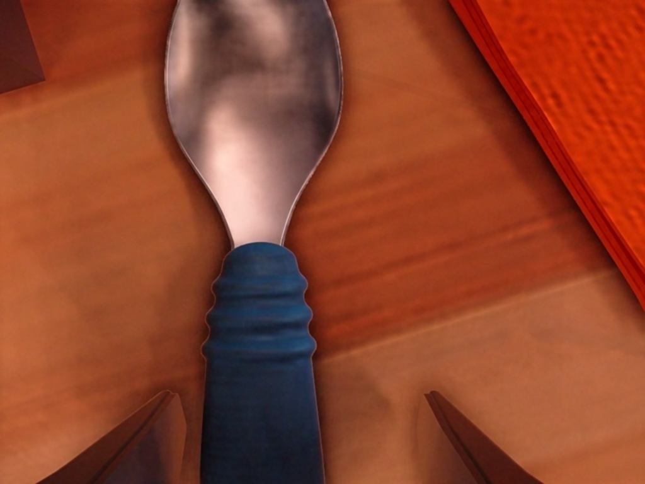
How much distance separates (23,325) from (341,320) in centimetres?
5.8

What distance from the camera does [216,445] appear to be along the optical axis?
0.118 metres

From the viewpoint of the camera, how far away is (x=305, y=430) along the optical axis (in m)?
0.120

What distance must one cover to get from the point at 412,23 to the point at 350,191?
32 millimetres

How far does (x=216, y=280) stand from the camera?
0.123 m

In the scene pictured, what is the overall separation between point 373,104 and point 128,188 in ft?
0.153

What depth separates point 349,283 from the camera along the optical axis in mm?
134

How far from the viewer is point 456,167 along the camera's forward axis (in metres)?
0.134

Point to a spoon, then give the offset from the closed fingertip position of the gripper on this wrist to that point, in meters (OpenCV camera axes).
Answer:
(263, 142), offset (-0.007, -0.046, 0.005)

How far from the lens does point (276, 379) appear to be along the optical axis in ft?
0.389

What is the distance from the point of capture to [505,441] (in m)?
0.136

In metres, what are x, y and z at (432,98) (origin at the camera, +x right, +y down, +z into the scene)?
(0.020, -0.026, 0.133)

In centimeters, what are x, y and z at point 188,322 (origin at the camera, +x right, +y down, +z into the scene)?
(-2.4, 1.5, 13.4)

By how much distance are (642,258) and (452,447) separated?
0.054 metres

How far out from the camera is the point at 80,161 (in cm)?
13.2
